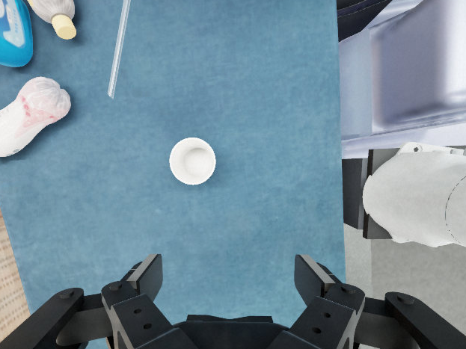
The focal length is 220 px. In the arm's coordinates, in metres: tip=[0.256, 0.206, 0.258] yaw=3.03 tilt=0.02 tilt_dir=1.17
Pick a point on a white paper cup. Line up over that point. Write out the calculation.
White paper cup: pixel (200, 164)
Spot straight below the gripper: (225, 198)
Gap right in the picture ≈ -0.048 m
Gap up in the picture ≈ 0.068 m
Picture right, in the arm's axes = (cos(yaw), sin(yaw)) = (cos(3.03), sin(3.03)) = (-0.994, 0.111)
Picture up, in the arm's axes = (-sin(yaw), cos(yaw)) = (-0.111, -0.994)
Move = gap right × picture right + gap up × picture up = -0.048 × (-0.994, 0.111) + 0.068 × (-0.111, -0.994) = (0.040, -0.073) m
Goal = tip + move = (0.256, 0.206) + (0.040, -0.073) = (0.296, 0.133) m
Length of the move = √(0.040² + (-0.073)²) = 0.083 m
Lined up to begin with (within 0.02 m)? 0.083 ≥ 0.02, so no
